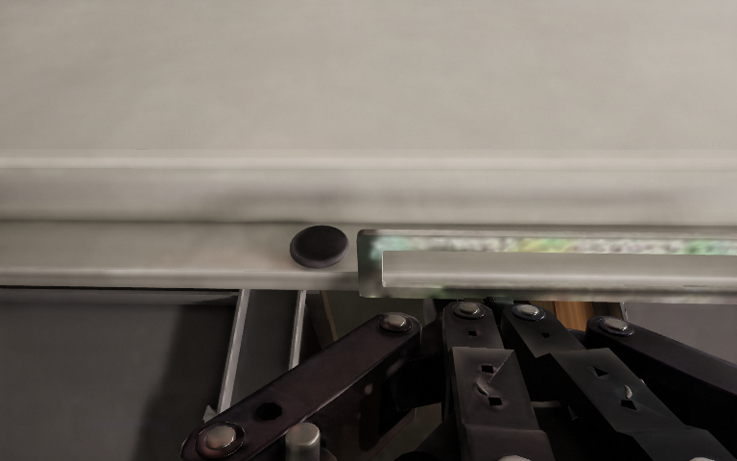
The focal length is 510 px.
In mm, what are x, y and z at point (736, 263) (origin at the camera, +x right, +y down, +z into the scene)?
(94, 8, 131)

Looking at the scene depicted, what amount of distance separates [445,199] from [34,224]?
12.1 cm

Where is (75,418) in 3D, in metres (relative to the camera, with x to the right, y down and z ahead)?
(-0.191, 0.122, 0.335)

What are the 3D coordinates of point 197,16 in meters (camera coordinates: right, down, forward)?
(-0.076, -0.095, 0.229)

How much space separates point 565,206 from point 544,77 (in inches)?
2.16

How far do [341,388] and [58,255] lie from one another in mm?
95

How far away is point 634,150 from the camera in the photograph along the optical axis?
0.137 m

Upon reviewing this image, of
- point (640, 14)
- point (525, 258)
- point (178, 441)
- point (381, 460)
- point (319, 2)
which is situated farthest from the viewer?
point (381, 460)

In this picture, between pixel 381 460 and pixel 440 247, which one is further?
pixel 381 460

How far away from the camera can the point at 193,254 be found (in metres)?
0.140

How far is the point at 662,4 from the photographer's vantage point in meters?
0.224

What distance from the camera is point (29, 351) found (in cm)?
36.0

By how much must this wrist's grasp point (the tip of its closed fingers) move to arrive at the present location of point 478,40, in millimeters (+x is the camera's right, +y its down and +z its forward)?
(12, -89, 30)

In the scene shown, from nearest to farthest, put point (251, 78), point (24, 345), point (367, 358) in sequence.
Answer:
point (367, 358), point (251, 78), point (24, 345)

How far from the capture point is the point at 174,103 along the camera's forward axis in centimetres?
16.6

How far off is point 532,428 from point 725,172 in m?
0.097

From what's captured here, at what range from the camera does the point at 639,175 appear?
0.133 m

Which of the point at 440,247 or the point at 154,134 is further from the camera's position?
the point at 154,134

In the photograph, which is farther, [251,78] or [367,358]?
[251,78]

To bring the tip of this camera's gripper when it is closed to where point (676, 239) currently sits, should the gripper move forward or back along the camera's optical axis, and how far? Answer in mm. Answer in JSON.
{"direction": "back", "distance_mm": 51}

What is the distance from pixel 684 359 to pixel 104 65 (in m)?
0.204

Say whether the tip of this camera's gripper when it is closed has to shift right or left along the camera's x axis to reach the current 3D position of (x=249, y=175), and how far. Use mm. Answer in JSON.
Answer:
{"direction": "left", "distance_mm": 62}

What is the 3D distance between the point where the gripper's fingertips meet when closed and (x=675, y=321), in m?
0.259

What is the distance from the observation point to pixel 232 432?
0.081 meters

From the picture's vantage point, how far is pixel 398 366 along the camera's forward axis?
109 millimetres

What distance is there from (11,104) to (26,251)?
0.190 ft

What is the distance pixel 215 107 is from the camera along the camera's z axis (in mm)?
163
